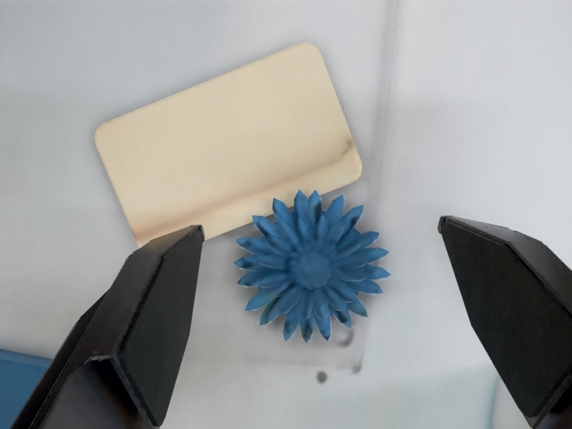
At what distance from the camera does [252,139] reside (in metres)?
0.126

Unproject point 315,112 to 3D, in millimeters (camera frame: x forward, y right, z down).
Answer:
(125, 11, -38)

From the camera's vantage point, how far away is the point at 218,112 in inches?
4.94

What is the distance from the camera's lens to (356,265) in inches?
4.87

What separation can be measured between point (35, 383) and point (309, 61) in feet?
0.534

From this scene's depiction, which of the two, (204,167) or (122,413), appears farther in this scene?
(204,167)

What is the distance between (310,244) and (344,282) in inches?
0.81

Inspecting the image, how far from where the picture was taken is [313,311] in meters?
0.129

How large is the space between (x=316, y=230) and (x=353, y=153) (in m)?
0.032

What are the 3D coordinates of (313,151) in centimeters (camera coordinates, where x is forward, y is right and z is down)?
(12.6, 1.0, -2.3)

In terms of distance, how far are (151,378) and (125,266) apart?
0.076 ft

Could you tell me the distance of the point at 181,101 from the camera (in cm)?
12.5

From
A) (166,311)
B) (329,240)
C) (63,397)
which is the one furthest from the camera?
(329,240)

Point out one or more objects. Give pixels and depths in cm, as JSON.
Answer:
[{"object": "blue flower", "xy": [325, 249], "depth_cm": 12.3}]

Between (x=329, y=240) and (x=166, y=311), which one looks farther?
(x=329, y=240)

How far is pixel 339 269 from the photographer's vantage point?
0.409ft

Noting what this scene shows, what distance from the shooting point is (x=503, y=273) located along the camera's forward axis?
74 mm

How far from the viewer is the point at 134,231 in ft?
0.421
